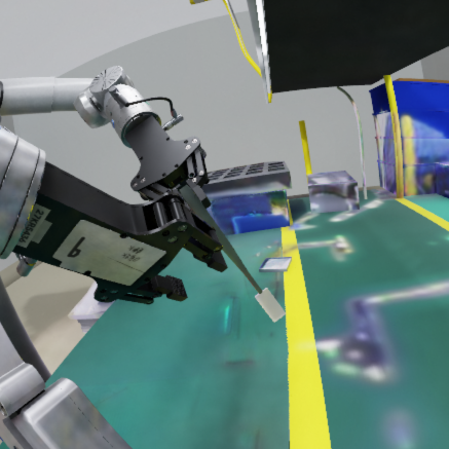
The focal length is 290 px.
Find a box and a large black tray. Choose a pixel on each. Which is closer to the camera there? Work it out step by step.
Box: pixel (321, 186), depth ≈ 91.1 cm
Large black tray: pixel (276, 177), depth ≈ 81.0 cm
Depths: 81.0 < 91.1
Closer to the camera: large black tray
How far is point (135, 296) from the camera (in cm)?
20.5
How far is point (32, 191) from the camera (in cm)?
9.4
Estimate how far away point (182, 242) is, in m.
0.173
